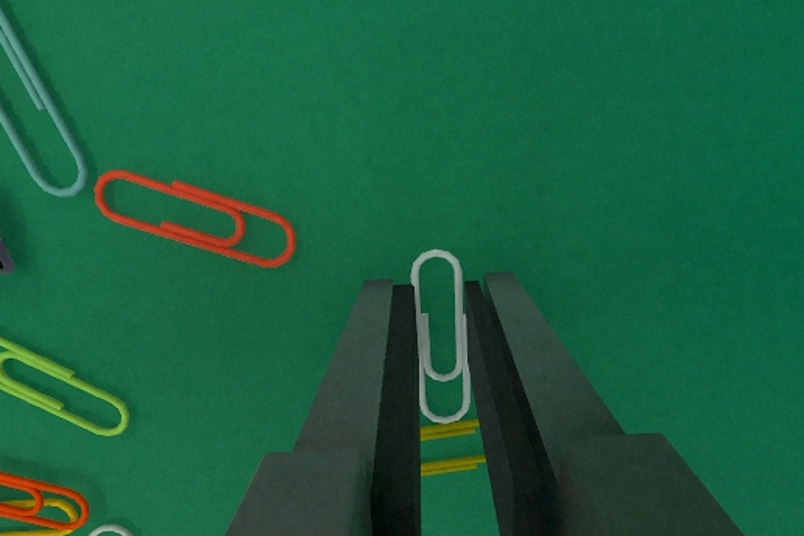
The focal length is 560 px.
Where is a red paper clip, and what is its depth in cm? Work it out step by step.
Pixel: (222, 206)
Edges: (95, 185), (295, 247)
Span in the image = √((295 - 95)² + (247 - 185)²) = 209 px
Actual span ≈ 2.7 cm
Distance from the camera = focal length × actual span / span in the image = 560 × 2.7 / 209 = 7.2 cm
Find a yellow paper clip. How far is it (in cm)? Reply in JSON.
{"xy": [447, 463], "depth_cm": 8.8}
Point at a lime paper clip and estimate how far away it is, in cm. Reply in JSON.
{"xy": [24, 352], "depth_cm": 8.3}
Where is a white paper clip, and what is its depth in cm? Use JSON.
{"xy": [415, 279], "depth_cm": 7.9}
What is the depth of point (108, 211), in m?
0.076
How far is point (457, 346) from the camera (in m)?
0.082
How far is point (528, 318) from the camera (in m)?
0.064
